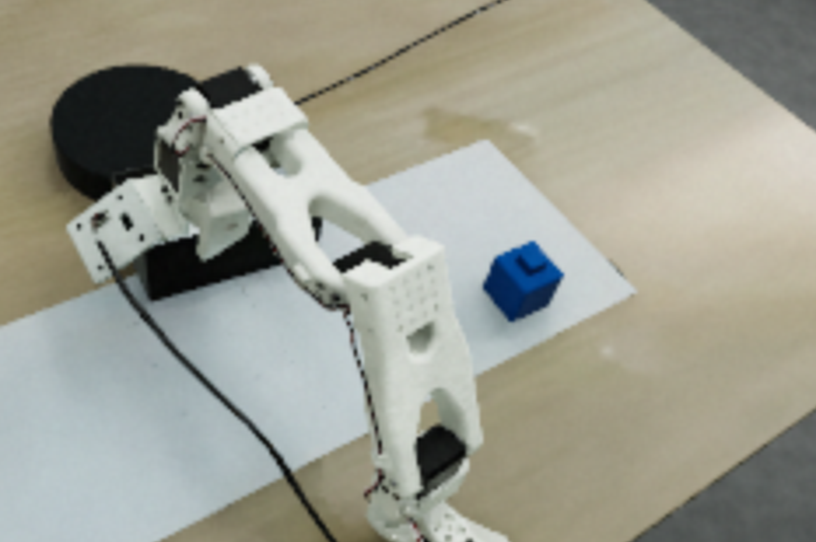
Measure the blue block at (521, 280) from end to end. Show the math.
Real size ~ 5.8 cm
Endpoints: (494, 303), (549, 258)
Apparent size = sqrt((549 - 494)**2 + (303 - 258)**2) = 71 px
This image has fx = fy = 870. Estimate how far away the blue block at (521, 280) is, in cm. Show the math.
Distance = focal length * real size / apparent size = 870 * 5.8 / 71 = 71.1 cm
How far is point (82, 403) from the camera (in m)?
0.62
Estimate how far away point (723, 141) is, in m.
0.88
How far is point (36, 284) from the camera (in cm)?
68.2
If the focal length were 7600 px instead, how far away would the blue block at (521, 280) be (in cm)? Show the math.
Distance = focal length * real size / apparent size = 7600 * 5.8 / 71 = 620.8 cm
